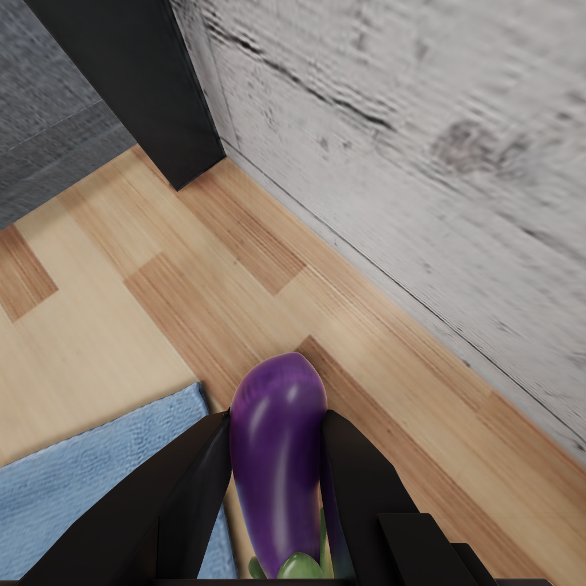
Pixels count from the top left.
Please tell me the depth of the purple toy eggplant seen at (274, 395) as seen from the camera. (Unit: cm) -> 6.0
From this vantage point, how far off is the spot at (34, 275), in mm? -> 112
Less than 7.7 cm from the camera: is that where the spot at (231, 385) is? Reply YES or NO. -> NO
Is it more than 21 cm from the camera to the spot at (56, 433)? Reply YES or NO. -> NO
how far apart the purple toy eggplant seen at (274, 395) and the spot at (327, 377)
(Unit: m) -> 0.046
